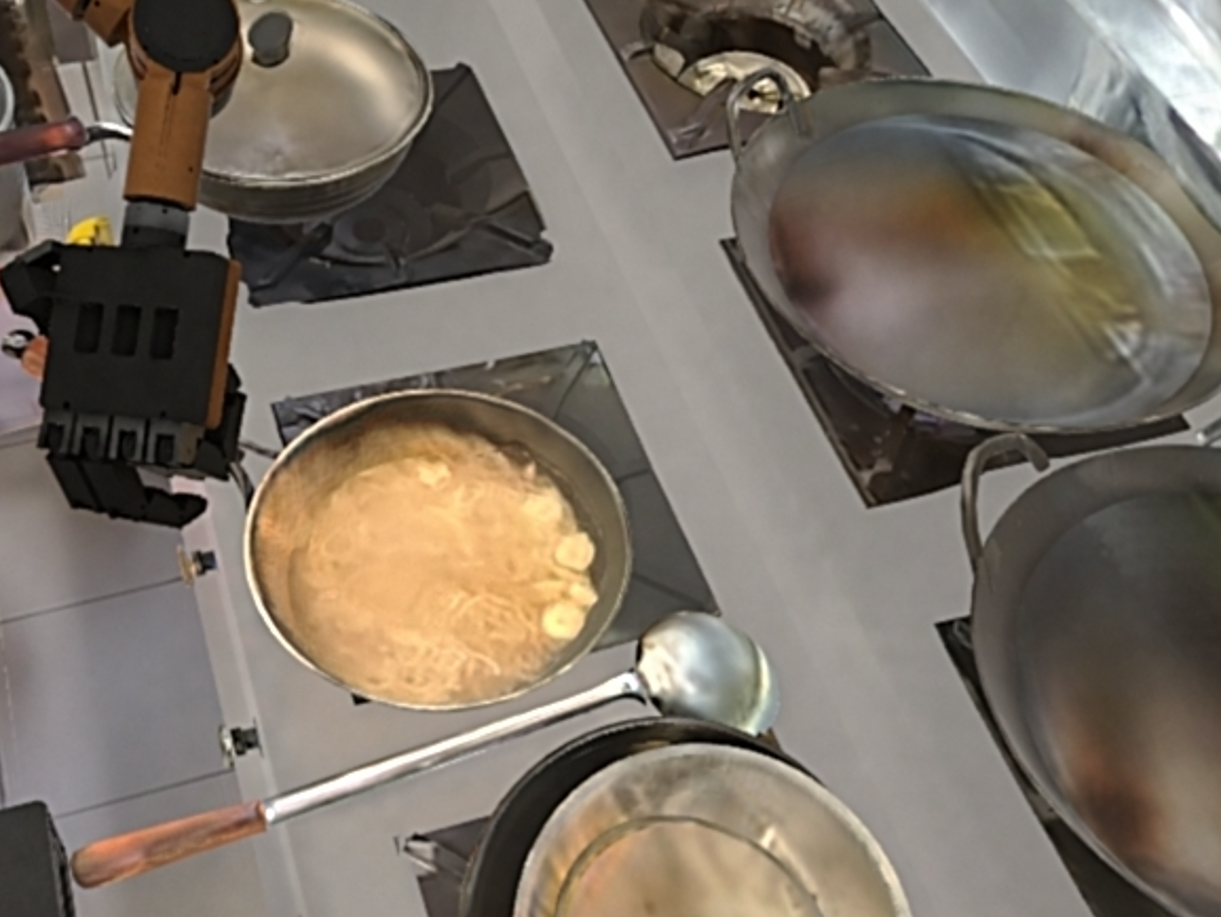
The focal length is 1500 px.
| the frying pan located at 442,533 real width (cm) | 28.3 |
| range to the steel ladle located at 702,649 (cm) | 113.3 |
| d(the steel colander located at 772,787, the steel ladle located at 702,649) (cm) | 16.2 |
